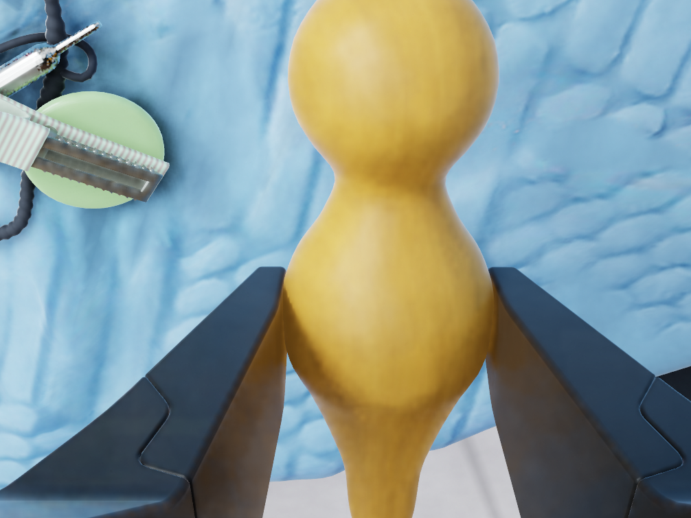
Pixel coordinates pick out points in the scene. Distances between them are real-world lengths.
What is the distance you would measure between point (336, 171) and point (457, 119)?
18mm

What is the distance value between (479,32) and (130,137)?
78mm

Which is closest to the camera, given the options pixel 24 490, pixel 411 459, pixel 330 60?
pixel 24 490

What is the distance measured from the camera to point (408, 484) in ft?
0.404

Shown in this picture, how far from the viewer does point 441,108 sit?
88 mm

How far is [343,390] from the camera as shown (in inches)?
4.11

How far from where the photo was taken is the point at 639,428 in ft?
0.250

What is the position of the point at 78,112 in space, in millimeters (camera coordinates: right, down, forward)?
(-47, -26, 139)

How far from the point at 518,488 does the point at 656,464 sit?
1.34 inches

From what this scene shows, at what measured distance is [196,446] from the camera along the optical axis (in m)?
0.074

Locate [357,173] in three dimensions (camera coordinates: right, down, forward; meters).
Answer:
(0.001, -0.010, 0.096)

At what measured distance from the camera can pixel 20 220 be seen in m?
0.155

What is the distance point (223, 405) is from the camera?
80 millimetres

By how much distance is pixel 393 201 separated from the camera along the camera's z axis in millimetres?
98

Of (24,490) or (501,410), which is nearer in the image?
(24,490)

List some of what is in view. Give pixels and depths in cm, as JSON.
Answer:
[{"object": "green hair clip", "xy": [97, 138], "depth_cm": 14.2}]

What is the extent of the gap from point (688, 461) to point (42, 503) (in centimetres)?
5.6

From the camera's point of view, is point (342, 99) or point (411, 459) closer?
point (342, 99)
